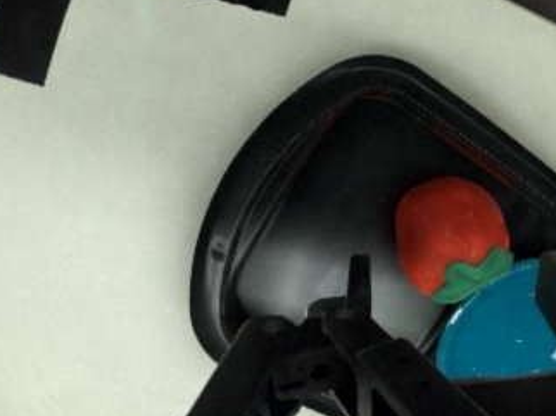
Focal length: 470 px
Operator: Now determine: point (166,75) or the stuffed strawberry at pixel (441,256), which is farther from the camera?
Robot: point (166,75)
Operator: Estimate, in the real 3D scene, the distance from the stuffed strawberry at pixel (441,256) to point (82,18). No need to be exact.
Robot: roughly 20 cm
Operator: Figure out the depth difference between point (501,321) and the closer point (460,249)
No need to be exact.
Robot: roughly 4 cm
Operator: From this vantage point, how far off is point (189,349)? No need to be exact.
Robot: roughly 23 cm
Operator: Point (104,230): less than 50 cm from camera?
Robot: yep
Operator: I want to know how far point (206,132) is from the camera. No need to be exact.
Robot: roughly 21 cm
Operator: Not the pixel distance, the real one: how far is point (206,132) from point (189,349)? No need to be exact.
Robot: roughly 11 cm
